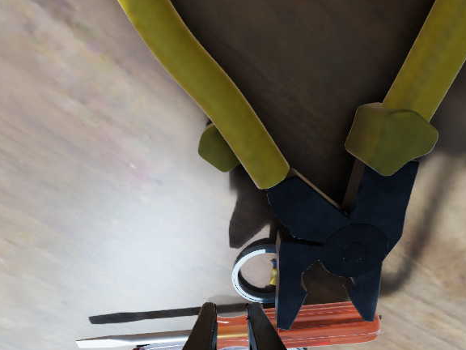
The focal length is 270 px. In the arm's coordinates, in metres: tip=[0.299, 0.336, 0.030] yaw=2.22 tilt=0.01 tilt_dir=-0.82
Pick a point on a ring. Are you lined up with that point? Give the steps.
Ring: at (270, 249)
Spot straight below the gripper: (232, 275)
Error right in the image ≈ 0.018 m
Error up in the image ≈ 0.015 m
Image right, in the arm's axes = (cos(yaw), sin(yaw)) = (cos(2.22), sin(2.22)) = (-0.605, 0.797)
Image up, in the arm's axes = (-sin(yaw), cos(yaw)) = (-0.797, -0.605)
Move = error right * image right + error up * image up = 0.018 * (-0.605, 0.797) + 0.015 * (-0.797, -0.605) = (-0.023, 0.005) m
New position = tip + move = (0.299, 0.336) + (-0.023, 0.005) = (0.276, 0.341) m
Distance to move = sqrt((-0.023)^2 + 0.005^2) = 0.024 m
Lined up (within 0.02 m)? 0.024 >= 0.02, so no
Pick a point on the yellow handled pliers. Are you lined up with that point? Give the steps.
Yellow handled pliers: at (461, 7)
Spot straight below the gripper: (232, 275)
Error right in the image ≈ 0.058 m
Error up in the image ≈ 0.103 m
Image right, in the arm's axes = (cos(yaw), sin(yaw)) = (cos(2.22), sin(2.22)) = (-0.605, 0.797)
Image up, in the arm's axes = (-sin(yaw), cos(yaw)) = (-0.797, -0.605)
Move = error right * image right + error up * image up = 0.058 * (-0.605, 0.797) + 0.103 * (-0.797, -0.605) = (-0.117, -0.016) m
New position = tip + move = (0.299, 0.336) + (-0.117, -0.016) = (0.182, 0.320) m
Distance to move = sqrt((-0.117)^2 + (-0.016)^2) = 0.118 m
Lined up (within 0.02 m)? 0.118 >= 0.02, so no
